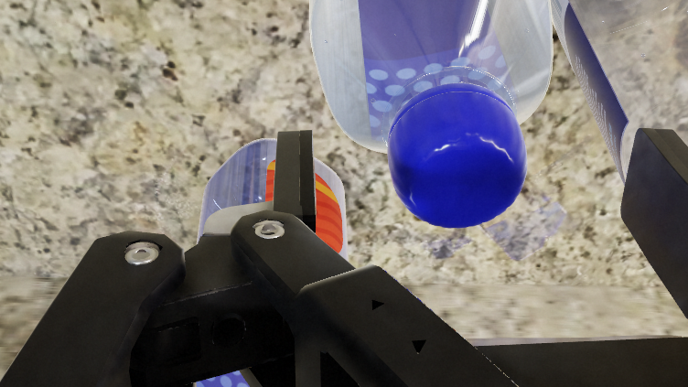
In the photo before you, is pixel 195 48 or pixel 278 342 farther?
pixel 195 48

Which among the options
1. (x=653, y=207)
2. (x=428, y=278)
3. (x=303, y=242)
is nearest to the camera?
(x=303, y=242)

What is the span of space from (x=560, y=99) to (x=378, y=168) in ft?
0.32

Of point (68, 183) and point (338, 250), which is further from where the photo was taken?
point (68, 183)

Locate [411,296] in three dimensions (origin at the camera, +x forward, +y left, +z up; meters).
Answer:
(0.097, -0.008, -0.013)

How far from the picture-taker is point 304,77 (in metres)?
0.37

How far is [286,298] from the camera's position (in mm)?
104

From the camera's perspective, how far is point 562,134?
1.316 feet

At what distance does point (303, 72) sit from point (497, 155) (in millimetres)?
210

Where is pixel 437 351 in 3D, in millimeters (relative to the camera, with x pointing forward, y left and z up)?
(88, -10, -17)

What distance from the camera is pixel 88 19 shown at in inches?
13.68

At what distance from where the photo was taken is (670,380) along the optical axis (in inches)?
3.72

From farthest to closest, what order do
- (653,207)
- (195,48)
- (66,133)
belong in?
1. (66,133)
2. (195,48)
3. (653,207)

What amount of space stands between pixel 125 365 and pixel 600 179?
364 millimetres

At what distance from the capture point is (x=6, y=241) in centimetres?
43.7

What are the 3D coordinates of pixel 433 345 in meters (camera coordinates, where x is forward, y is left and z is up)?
(0.089, -0.010, -0.017)

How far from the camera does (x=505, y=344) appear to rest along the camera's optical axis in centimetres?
10.3

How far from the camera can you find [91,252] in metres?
0.11

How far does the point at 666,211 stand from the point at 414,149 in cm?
5.3

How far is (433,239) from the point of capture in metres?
0.45

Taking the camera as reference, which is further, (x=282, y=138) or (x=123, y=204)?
(x=123, y=204)

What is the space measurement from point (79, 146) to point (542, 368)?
1.112 feet

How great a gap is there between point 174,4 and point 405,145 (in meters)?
0.20
